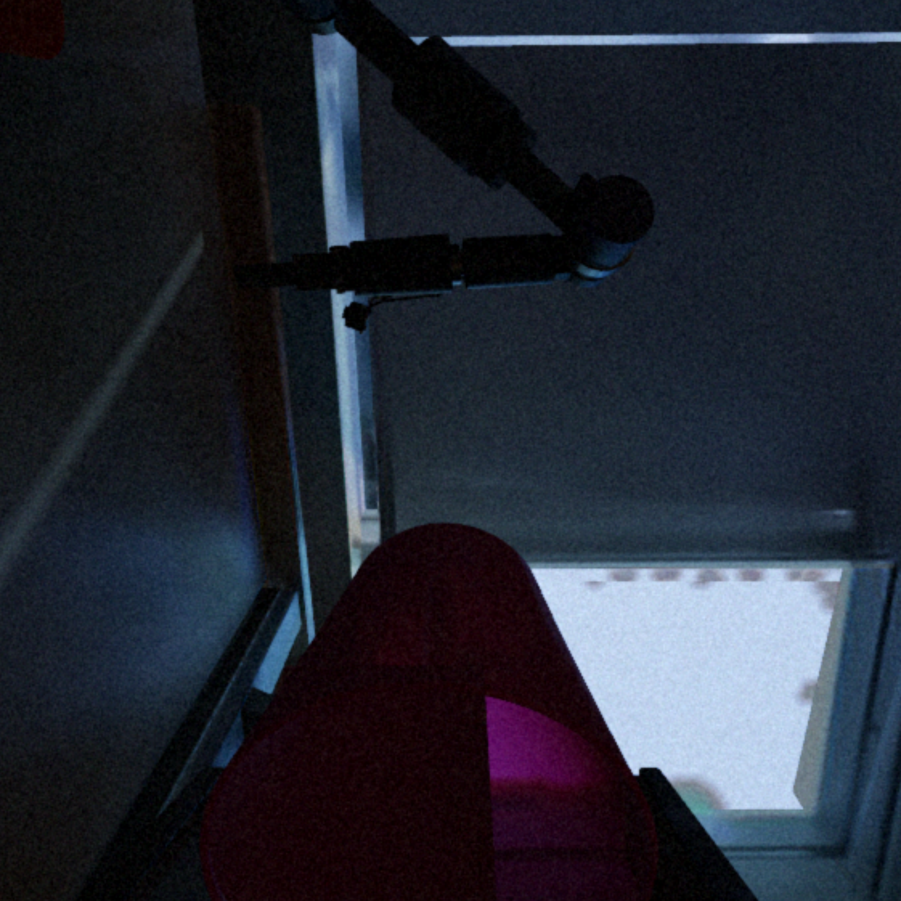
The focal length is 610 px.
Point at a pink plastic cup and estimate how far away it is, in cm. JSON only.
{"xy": [466, 815], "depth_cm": 15.3}
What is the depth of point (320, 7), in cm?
52.6
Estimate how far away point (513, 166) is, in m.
0.542
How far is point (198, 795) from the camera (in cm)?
11.6
